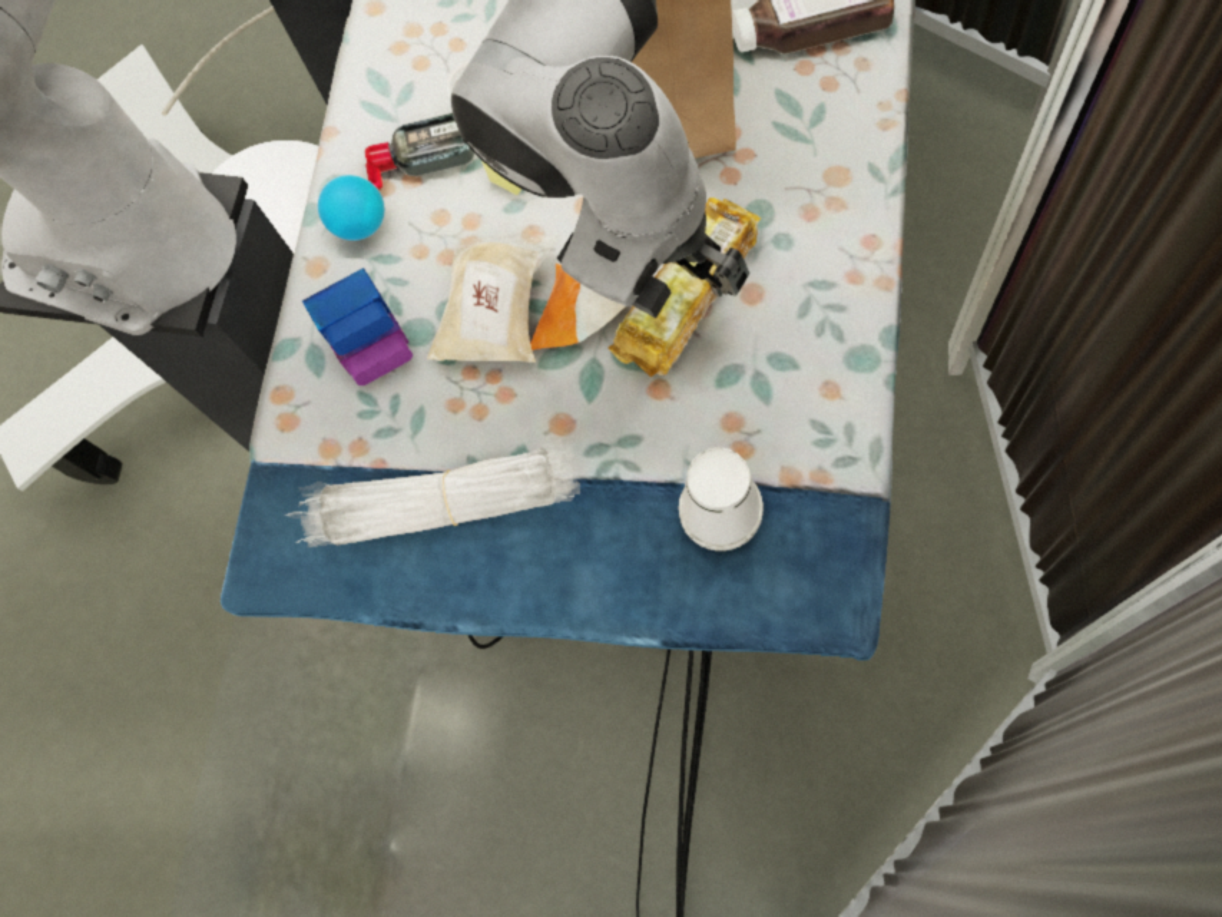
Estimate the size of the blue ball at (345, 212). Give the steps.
True span ~ 6.2 cm
Edge pixels: (328, 230), (373, 184)
Span in the image = sqrt((373 - 328)**2 + (230 - 184)**2) = 64 px
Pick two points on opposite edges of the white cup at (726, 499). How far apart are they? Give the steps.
True span ~ 7.4 cm
Edge pixels: (679, 499), (761, 499)
Span in the image = 761 - 679 = 82 px
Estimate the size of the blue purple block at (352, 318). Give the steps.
True span ~ 9.5 cm
Edge pixels: (332, 283), (385, 373)
Span in the image = sqrt((385 - 332)**2 + (373 - 283)**2) = 104 px
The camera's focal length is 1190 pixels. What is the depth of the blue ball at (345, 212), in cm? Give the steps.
Distance = focal length * true span / span in the image = 1190 * 6.2 / 64 = 115.3 cm
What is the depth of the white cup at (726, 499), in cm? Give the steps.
Distance = focal length * true span / span in the image = 1190 * 7.4 / 82 = 107.4 cm
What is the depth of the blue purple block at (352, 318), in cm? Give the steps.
Distance = focal length * true span / span in the image = 1190 * 9.5 / 104 = 108.7 cm
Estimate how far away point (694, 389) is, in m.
1.131
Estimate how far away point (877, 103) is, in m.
1.232
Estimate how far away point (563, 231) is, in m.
1.188
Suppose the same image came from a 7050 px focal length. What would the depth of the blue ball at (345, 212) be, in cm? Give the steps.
Distance = focal length * true span / span in the image = 7050 * 6.2 / 64 = 683.0 cm
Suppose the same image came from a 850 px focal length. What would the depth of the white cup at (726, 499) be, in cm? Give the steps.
Distance = focal length * true span / span in the image = 850 * 7.4 / 82 = 76.7 cm
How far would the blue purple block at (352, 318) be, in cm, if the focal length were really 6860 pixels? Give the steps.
Distance = focal length * true span / span in the image = 6860 * 9.5 / 104 = 626.6 cm
